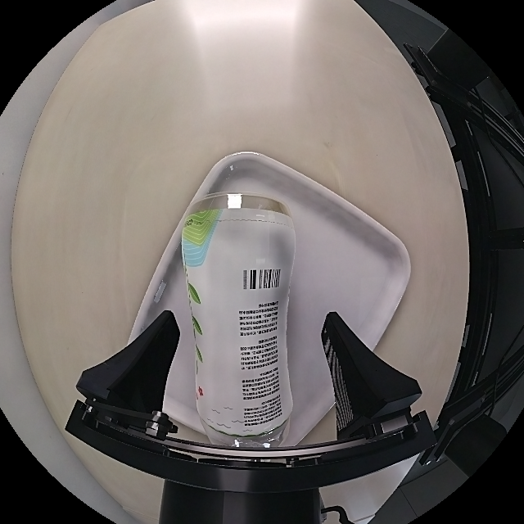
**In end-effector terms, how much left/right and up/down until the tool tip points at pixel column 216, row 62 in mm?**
left by 47, then up by 226

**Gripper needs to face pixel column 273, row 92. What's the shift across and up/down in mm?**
right by 20, then up by 169

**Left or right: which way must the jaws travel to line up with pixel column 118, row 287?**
left

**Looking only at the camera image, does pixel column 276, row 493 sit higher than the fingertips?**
no

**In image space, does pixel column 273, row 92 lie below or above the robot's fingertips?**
above

